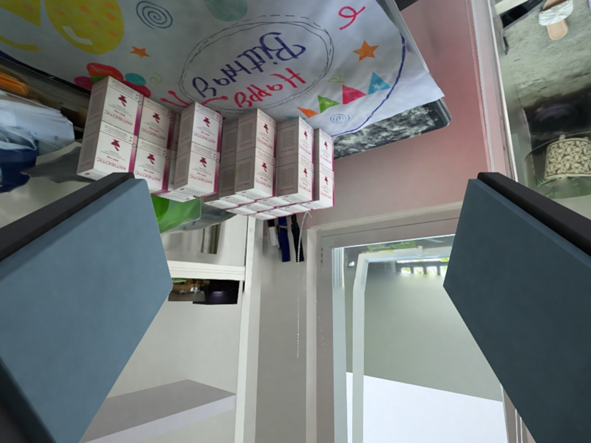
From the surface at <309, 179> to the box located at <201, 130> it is 259 millimetres.
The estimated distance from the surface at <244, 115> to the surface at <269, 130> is 63 millimetres.
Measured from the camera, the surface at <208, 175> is 676 millimetres away.
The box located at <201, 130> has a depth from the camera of 680 millimetres.
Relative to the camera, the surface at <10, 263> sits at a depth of 39 millimetres.
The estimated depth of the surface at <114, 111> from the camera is 608 millimetres.
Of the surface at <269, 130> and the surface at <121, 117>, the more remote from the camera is the surface at <269, 130>.
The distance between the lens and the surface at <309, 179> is 730 millimetres.
